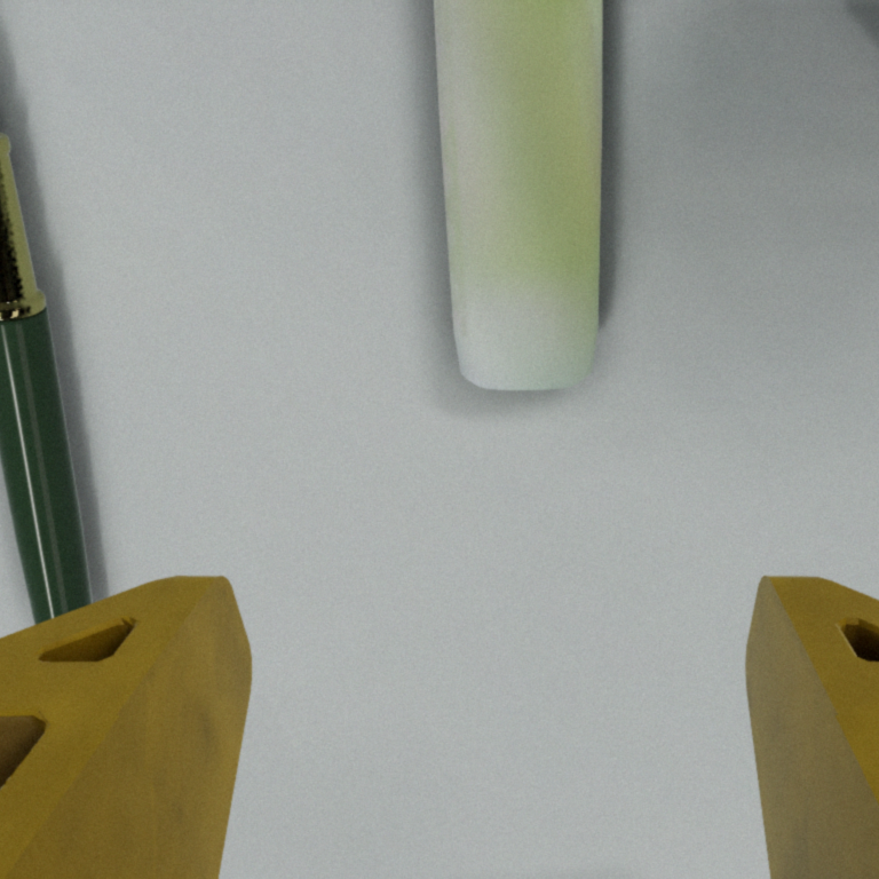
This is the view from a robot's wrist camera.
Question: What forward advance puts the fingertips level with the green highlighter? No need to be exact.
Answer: Roughly 0.09 meters.

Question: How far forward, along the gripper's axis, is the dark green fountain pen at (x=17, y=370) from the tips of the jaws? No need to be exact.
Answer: Roughly 0.08 meters.

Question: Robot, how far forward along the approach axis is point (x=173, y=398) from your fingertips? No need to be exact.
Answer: Roughly 0.09 meters.

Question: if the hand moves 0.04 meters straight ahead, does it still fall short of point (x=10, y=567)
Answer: Yes.

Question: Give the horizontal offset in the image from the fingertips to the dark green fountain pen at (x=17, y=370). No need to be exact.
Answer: 0.09 meters to the left.

